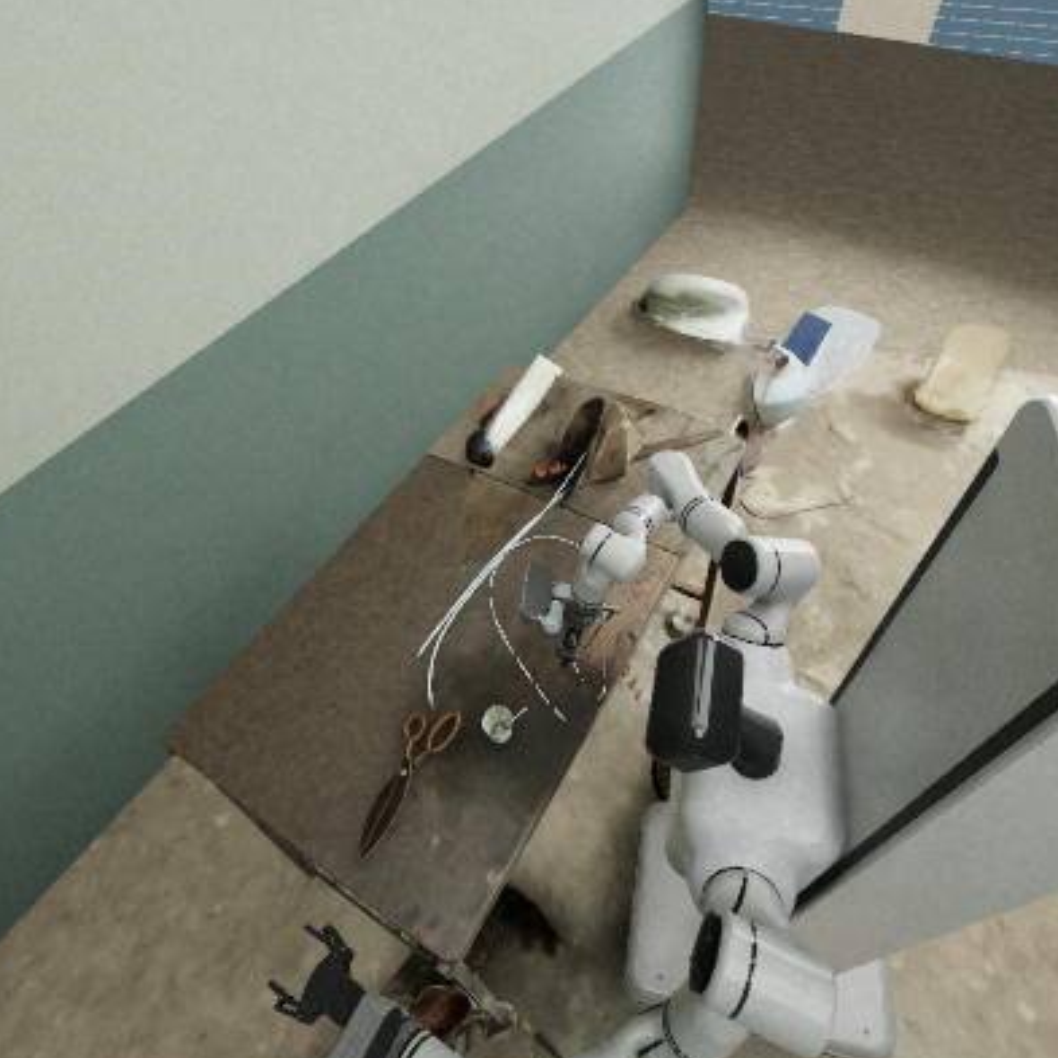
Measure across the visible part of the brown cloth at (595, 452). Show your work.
Physical span ~ 21.3 cm
Opposite edges: (577, 489), (620, 404)
Span in pixels = sqrt((620 - 577)**2 + (489 - 404)**2) = 95 px
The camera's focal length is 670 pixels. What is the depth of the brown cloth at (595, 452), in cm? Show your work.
Depth = focal length * physical span / span in pixels = 670 * 21.3 / 95 = 150.2 cm
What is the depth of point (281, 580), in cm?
211.2
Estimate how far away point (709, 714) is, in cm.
70.5
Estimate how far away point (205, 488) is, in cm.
173.1
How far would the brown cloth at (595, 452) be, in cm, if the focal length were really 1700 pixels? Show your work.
Depth = focal length * physical span / span in pixels = 1700 * 21.3 / 95 = 381.2 cm
